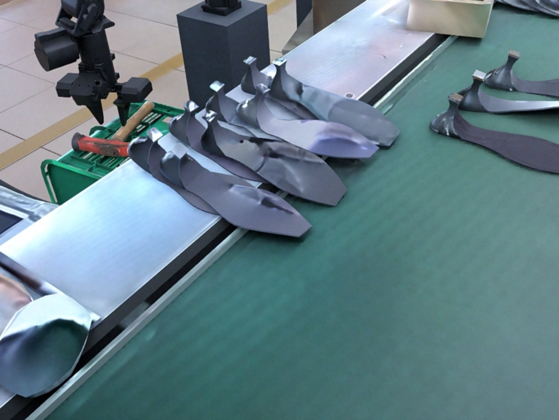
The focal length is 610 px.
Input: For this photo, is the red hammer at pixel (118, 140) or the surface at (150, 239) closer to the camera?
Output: the surface at (150, 239)
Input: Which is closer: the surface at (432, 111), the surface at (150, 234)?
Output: the surface at (150, 234)
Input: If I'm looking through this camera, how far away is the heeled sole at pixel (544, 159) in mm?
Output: ~856 millimeters
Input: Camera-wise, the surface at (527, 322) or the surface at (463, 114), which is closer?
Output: the surface at (527, 322)
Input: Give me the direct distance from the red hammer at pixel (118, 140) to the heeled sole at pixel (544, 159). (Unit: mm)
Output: ~837 millimeters
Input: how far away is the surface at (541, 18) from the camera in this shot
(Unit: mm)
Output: ~1254 millimeters
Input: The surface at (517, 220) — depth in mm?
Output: ~764 millimeters
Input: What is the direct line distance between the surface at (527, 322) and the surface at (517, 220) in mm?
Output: ~167 millimeters
